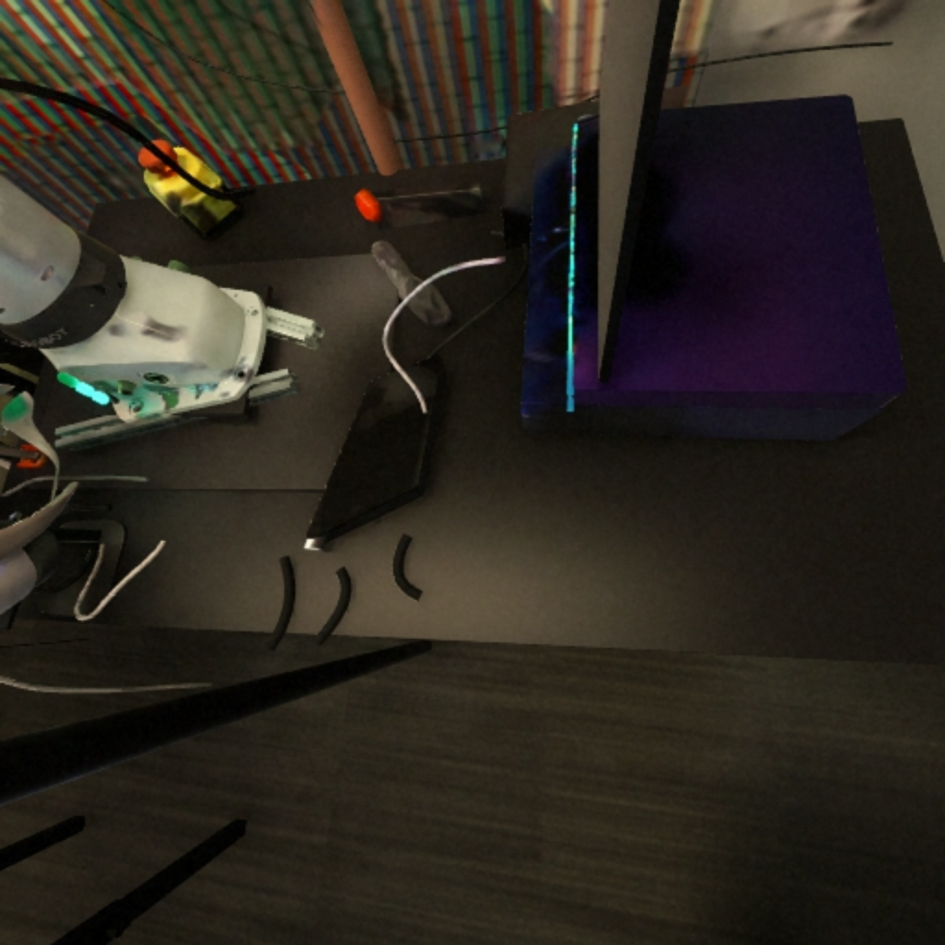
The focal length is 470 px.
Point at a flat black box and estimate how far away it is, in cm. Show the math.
Pixel: (386, 460)
Edge pixels: (358, 527), (430, 356)
Span in the image = √((430 - 358)² + (527 - 356)²) = 186 px
Real span ≈ 20.4 cm
Distance = focal length × real span / span in the image = 470 × 20.4 / 186 = 51.5 cm
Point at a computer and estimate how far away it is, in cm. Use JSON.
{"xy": [676, 303], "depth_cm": 41.8}
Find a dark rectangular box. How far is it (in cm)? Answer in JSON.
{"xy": [556, 272], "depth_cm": 48.0}
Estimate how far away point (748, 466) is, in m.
0.472
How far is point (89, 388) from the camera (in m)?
0.513
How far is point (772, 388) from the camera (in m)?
0.384
